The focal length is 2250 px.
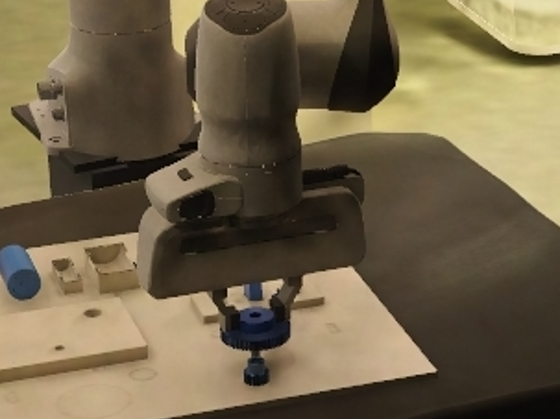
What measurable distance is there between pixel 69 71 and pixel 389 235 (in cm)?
42.8

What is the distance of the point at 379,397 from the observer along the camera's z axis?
6.347 feet

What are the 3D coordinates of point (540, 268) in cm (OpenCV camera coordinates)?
(25.2, 5.7, 217.1)

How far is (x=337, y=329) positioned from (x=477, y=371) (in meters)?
0.14

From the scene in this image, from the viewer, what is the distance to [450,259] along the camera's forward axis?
2.20 meters

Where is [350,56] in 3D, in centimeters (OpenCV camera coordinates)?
(6.0, -13.1, 192.4)

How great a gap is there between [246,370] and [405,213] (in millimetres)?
404

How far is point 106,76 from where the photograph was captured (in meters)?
2.42

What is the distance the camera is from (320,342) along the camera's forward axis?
2024 mm

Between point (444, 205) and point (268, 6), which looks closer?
point (268, 6)

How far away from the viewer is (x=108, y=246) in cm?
218.3

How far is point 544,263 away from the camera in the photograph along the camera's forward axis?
7.158ft

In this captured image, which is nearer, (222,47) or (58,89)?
(222,47)

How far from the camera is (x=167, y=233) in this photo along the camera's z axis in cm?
189.1

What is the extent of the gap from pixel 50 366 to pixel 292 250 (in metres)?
0.24

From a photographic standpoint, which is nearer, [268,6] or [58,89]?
[268,6]

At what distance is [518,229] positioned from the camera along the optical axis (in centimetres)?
225.3
